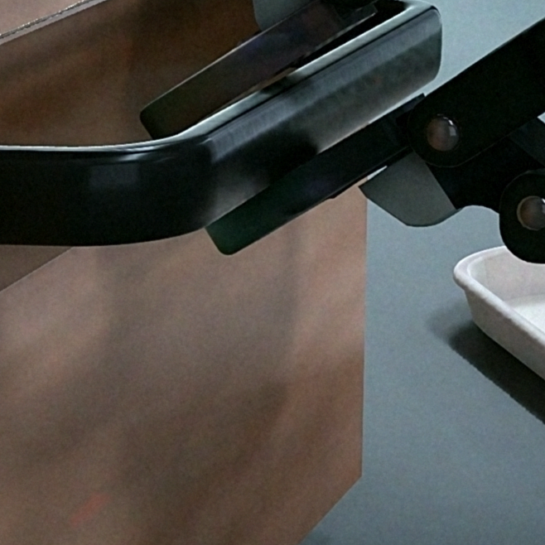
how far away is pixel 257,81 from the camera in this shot 493 mm
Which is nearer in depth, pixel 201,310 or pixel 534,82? pixel 534,82
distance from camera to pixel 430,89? 1232 mm
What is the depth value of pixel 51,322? 502 mm
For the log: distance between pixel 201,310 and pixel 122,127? 63 mm
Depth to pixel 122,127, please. 522 mm
